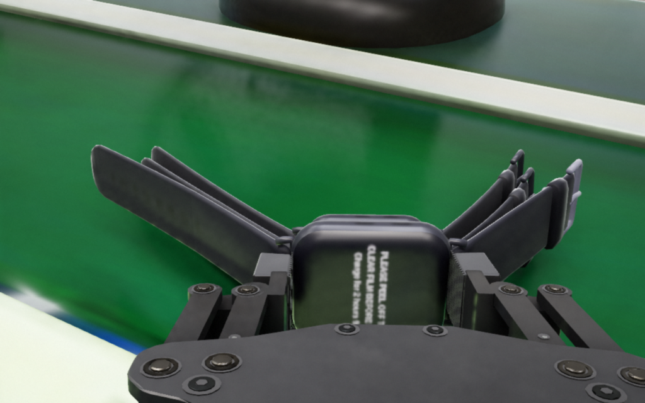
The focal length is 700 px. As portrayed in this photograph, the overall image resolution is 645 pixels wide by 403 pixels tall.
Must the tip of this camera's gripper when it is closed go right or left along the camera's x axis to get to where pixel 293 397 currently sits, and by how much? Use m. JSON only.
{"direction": "left", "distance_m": 0.017}

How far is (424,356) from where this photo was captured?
12.1cm

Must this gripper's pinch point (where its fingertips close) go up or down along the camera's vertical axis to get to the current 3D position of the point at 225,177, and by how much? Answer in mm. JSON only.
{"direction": "up", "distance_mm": 32}

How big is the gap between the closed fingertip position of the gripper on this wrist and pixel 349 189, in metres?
0.142

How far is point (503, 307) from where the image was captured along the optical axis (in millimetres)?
149

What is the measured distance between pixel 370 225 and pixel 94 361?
0.104m

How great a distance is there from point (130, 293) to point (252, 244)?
82 mm

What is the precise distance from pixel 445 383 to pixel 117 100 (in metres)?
0.348

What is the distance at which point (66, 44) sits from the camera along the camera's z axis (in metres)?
0.506

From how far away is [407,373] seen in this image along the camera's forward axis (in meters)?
0.115

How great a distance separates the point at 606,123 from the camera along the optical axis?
0.378m

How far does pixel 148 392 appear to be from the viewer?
4.27 inches

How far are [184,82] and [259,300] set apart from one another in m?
0.314

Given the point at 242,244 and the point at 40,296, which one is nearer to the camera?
the point at 242,244

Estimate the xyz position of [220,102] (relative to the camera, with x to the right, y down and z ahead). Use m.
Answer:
(-0.061, -0.059, 0.415)

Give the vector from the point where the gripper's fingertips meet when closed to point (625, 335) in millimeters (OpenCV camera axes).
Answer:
(92, 26, 54)

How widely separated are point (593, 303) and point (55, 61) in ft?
1.248

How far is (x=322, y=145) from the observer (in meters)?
0.366

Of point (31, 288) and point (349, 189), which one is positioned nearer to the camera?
point (31, 288)

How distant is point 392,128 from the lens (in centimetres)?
38.5

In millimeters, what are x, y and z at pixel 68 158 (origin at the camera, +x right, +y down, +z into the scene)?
(-128, -21, 351)

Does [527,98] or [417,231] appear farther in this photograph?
[527,98]

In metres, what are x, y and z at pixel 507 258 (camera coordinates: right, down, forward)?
(0.056, 0.017, 0.210)

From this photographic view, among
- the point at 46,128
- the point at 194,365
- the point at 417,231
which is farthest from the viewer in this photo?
the point at 46,128

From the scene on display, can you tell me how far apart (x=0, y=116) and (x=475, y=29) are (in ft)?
1.099

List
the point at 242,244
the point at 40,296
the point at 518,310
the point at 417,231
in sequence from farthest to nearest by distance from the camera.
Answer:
the point at 40,296 > the point at 242,244 > the point at 417,231 > the point at 518,310

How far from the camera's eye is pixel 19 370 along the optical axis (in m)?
0.218
